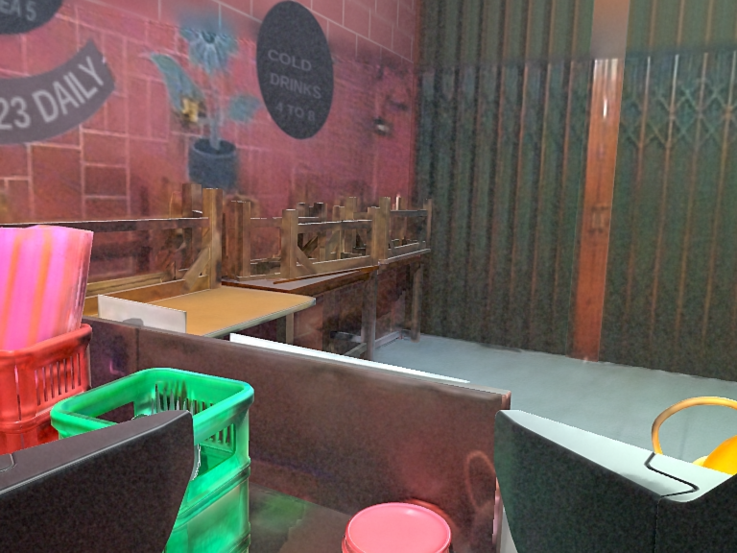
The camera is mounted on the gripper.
Input: If the end effector should aim straight at the surface at [205, 545], what in-plane move is needed?
Output: Jog 10 cm to the left and 18 cm down.
Input: How much more forward travel do the fingers need to be level with the surface at [205, 545]?
Output: The surface at [205, 545] is 27 cm ahead.
Input: Tell me the sideways distance I'd have to cover to line up with the surface at [205, 390].
Output: About 11 cm to the left, I think.
